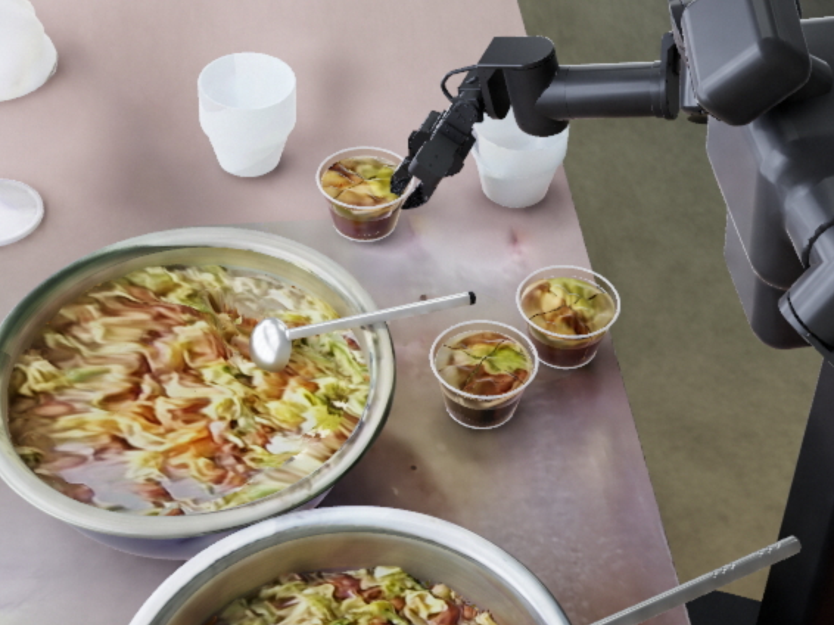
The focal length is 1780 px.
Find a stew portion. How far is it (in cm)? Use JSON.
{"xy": [151, 445], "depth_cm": 217.9}
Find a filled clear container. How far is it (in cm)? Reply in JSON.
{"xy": [395, 214], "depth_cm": 266.4}
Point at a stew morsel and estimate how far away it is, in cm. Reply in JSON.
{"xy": [458, 373], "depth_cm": 237.2}
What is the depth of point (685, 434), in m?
3.416
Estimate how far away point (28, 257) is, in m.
2.608
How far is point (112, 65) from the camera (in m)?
2.987
